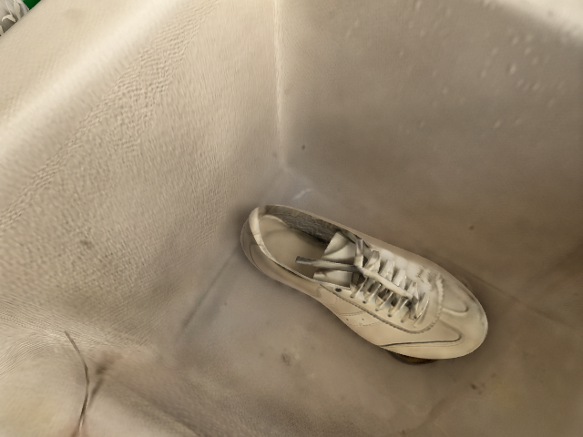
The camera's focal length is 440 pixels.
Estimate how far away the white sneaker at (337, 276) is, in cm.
39.8
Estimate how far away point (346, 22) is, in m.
0.280
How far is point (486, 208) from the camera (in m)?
0.363
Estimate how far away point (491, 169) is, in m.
0.324
